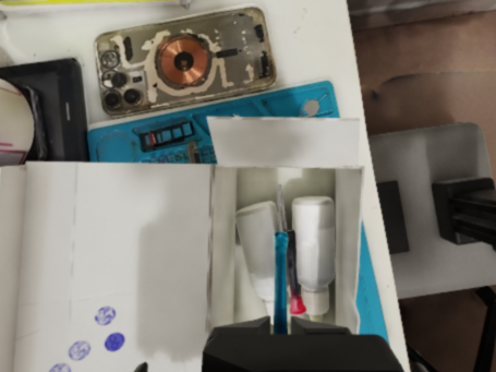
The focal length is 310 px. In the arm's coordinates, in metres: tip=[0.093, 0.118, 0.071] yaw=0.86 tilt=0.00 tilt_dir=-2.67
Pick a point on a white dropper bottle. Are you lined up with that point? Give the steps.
White dropper bottle: pixel (315, 276)
Where the gripper would land: (280, 293)
Error right in the picture ≈ 0.027 m
Error up in the picture ≈ 0.014 m
Picture right, in the arm's axes = (cos(yaw), sin(yaw)) = (cos(0.86), sin(0.86)) = (0.652, 0.758)
Picture up, in the arm's axes = (-sin(yaw), cos(yaw)) = (-0.758, 0.652)
Move = error right × picture right + error up × picture up = 0.027 × (0.652, 0.758) + 0.014 × (-0.758, 0.652) = (0.007, 0.030) m
Target = tip + move = (0.093, 0.118) + (0.007, 0.030) = (0.100, 0.148) m
Length of the move = √(0.007² + 0.030²) = 0.031 m
Lined up (within 0.02 m)? 0.031 ≥ 0.02, so no
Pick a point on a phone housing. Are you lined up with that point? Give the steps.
Phone housing: pixel (195, 40)
Where the gripper would land: (280, 293)
Error right in the picture ≈ -0.077 m
Error up in the picture ≈ 0.216 m
Picture right, in the arm's axes = (cos(yaw), sin(yaw)) = (cos(0.86), sin(0.86)) = (0.652, 0.758)
Picture up, in the arm's axes = (-sin(yaw), cos(yaw)) = (-0.758, 0.652)
Move = error right × picture right + error up × picture up = -0.077 × (0.652, 0.758) + 0.216 × (-0.758, 0.652) = (-0.214, 0.082) m
Target = tip + move = (0.093, 0.118) + (-0.214, 0.082) = (-0.121, 0.200) m
Length of the move = √((-0.214)² + 0.082²) = 0.229 m
Lined up (within 0.02 m)? 0.229 ≥ 0.02, so no
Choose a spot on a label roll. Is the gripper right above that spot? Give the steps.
Label roll: pixel (3, 144)
Where the gripper would land: (280, 293)
Error right in the picture ≈ -0.215 m
Error up in the picture ≈ 0.117 m
Picture right, in the arm's axes = (cos(yaw), sin(yaw)) = (cos(0.86), sin(0.86)) = (0.652, 0.758)
Picture up, in the arm's axes = (-sin(yaw), cos(yaw)) = (-0.758, 0.652)
Move = error right × picture right + error up × picture up = -0.215 × (0.652, 0.758) + 0.117 × (-0.758, 0.652) = (-0.229, -0.087) m
Target = tip + move = (0.093, 0.118) + (-0.229, -0.087) = (-0.136, 0.031) m
Length of the move = √((-0.229)² + (-0.087)²) = 0.245 m
Lined up (within 0.02 m)? 0.245 ≥ 0.02, so no
